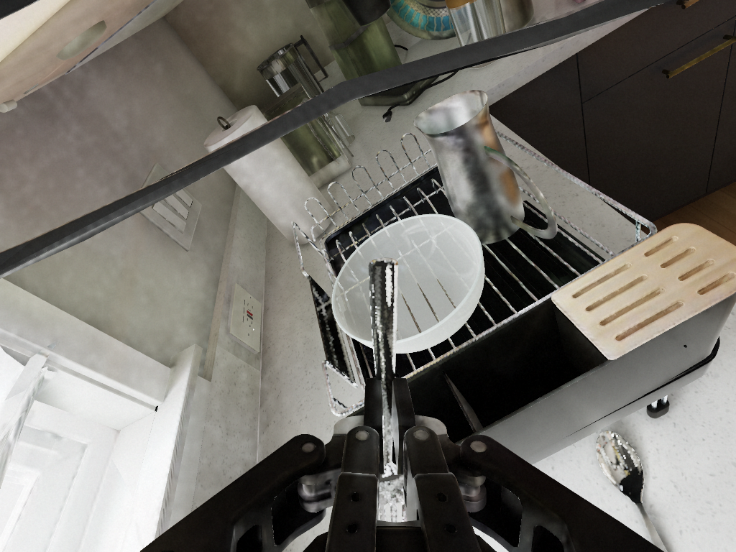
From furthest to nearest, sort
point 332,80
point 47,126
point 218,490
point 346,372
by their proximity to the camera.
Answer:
point 332,80
point 47,126
point 218,490
point 346,372

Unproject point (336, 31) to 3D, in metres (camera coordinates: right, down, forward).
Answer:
(-0.087, -0.681, 1.019)

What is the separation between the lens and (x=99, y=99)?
0.670m

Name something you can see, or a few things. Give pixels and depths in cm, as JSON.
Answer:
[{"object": "coffee press", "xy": [293, 71], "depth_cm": 116.3}, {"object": "bowl", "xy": [420, 240], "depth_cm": 48.8}, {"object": "metal drinkware container", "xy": [461, 137], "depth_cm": 36.6}]

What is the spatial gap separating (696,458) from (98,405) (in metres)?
0.621

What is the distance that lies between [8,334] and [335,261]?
0.438m

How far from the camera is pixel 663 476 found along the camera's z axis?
1.078ft

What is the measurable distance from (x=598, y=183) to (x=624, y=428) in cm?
106.4

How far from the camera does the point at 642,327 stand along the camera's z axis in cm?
23.4

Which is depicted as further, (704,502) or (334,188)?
(334,188)

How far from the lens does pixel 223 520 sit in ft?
0.315

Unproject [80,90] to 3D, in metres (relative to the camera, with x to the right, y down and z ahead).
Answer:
(-0.498, -0.320, 0.633)

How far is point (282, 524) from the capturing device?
0.119 m

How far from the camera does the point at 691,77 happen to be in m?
1.007

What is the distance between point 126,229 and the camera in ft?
1.881

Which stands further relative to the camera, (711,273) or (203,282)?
(203,282)

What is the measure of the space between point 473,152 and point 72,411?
54.4cm

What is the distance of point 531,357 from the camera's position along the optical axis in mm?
322
